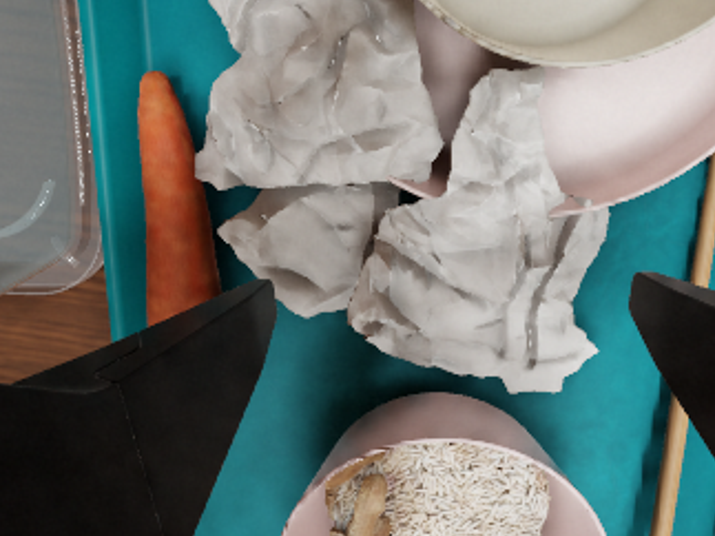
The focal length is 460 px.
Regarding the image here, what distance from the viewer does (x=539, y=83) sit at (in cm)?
14.0

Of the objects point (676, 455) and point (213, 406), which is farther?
point (676, 455)

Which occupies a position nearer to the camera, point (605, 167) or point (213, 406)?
point (213, 406)

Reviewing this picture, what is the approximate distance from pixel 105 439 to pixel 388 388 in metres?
0.151

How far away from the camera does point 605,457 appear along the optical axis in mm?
202

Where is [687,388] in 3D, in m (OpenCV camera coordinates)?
(0.065, 0.023, 0.086)

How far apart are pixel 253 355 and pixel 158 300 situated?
0.289ft

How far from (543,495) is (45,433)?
194 millimetres

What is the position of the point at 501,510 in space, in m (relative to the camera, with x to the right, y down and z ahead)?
(0.061, 0.100, 0.196)

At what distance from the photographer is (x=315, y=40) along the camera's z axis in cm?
12.3

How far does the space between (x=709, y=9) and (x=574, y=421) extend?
0.163 m

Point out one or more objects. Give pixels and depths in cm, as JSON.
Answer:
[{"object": "orange carrot", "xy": [164, 158], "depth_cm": 16.5}, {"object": "white crumpled napkin", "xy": [448, 269], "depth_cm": 15.9}, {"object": "food scraps", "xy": [366, 528], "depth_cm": 20.7}]

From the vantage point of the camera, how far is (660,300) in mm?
91

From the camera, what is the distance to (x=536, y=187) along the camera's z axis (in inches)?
5.71

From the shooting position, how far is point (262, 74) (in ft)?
0.454

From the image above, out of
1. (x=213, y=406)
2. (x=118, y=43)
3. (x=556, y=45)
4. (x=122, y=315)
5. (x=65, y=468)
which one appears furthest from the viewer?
(x=122, y=315)

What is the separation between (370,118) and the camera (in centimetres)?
13.8

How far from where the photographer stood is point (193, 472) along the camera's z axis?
0.083m
